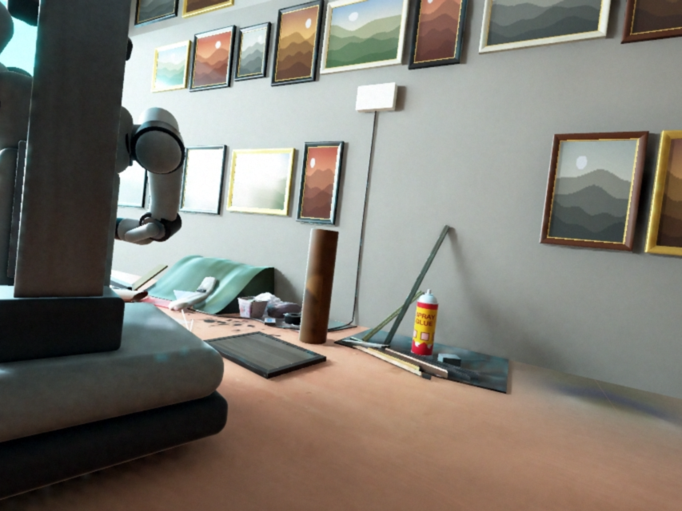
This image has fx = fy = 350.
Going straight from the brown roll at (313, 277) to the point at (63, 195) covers 3.0 ft.
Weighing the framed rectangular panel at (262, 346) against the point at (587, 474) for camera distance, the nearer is the point at (587, 474).
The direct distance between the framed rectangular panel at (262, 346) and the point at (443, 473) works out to 2.4 ft.
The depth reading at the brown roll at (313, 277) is 4.4 ft.
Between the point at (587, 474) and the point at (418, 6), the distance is 6.2 ft.
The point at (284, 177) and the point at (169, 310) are 3.0 ft apart.
